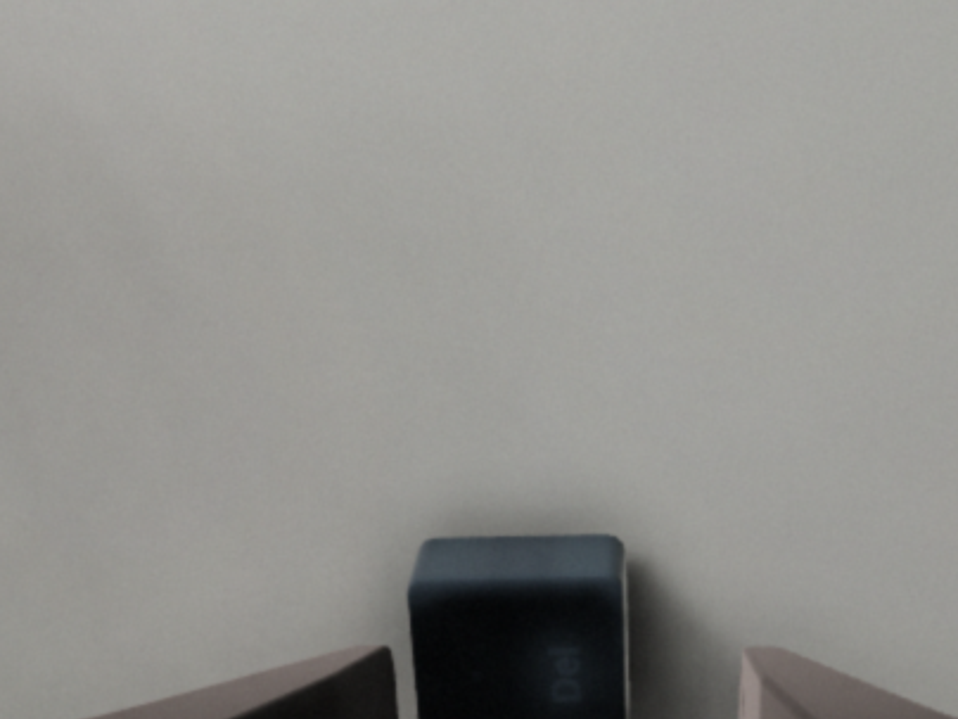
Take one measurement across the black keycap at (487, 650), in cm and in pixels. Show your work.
Physical span ~ 1.6 cm
Edge pixels: (410, 652), (628, 647)
Span in the image = sqrt((628 - 410)**2 + (652 - 647)**2) = 218 px
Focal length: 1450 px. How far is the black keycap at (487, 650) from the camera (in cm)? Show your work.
Distance = focal length * physical span / span in the image = 1450 * 1.6 / 218 = 10.6 cm
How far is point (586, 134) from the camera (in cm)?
10.2
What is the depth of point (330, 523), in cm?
11.3
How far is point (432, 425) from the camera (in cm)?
11.0
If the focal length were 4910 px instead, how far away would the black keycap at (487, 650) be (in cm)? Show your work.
Distance = focal length * physical span / span in the image = 4910 * 1.6 / 218 = 36.0 cm
